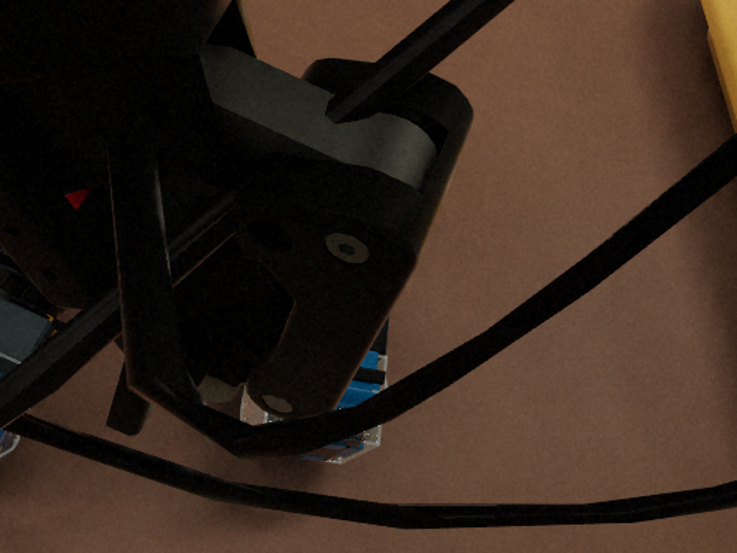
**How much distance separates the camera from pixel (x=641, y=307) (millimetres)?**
approximately 338mm

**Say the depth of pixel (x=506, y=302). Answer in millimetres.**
approximately 321mm

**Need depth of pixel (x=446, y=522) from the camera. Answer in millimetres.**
approximately 135mm

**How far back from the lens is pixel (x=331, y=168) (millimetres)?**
approximately 120mm

